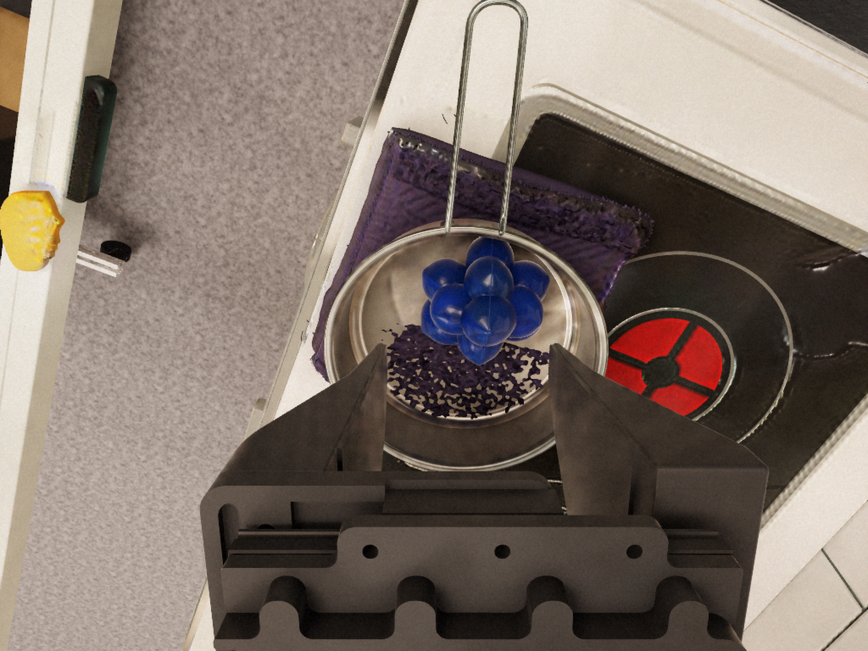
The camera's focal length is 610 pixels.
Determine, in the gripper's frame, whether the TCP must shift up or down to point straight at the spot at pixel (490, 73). Up.
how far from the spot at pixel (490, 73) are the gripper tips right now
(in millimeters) 107 mm.
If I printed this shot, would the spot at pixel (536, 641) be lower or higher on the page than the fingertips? Lower.
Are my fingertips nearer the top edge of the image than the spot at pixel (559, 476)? Yes.
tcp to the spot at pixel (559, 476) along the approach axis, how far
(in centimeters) 8.2 cm.
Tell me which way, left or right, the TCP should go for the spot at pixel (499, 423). Right.
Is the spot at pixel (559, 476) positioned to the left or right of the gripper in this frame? Right.
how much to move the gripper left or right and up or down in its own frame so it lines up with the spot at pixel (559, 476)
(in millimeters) 49 mm to the right, then 85 mm down.
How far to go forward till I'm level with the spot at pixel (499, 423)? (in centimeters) 5.7 cm.
